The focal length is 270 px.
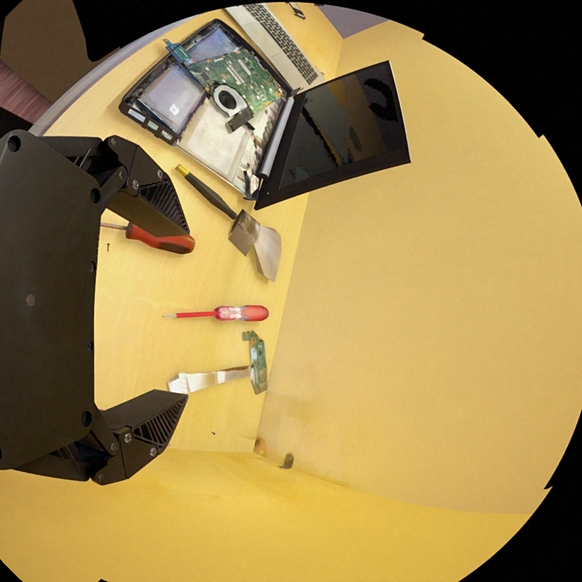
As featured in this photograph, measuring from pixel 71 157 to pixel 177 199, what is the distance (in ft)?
0.267

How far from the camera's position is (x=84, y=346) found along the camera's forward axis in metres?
0.063

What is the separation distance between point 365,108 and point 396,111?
6.1 cm

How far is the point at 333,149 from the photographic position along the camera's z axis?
349 mm

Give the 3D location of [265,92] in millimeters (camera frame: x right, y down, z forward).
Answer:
(-50, -384, 431)

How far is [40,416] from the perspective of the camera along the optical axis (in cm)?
4.2

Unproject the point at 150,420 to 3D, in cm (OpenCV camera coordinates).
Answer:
(-7.1, 6.6, 11.5)

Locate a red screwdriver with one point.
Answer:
(246, 314)

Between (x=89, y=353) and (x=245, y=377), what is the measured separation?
32.1 cm

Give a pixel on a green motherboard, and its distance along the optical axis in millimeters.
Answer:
(250,84), 400 millimeters

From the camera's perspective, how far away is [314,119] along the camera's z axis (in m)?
0.417

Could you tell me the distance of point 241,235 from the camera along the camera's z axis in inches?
14.82

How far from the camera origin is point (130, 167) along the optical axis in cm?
9.9

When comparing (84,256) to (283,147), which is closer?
(84,256)

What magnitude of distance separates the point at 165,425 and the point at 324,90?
60.4 cm

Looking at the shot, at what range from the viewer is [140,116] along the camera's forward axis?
0.820 ft

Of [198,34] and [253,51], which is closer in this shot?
[198,34]

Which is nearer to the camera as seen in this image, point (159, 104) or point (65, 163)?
point (65, 163)

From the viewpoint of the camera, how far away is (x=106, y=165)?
9.3cm
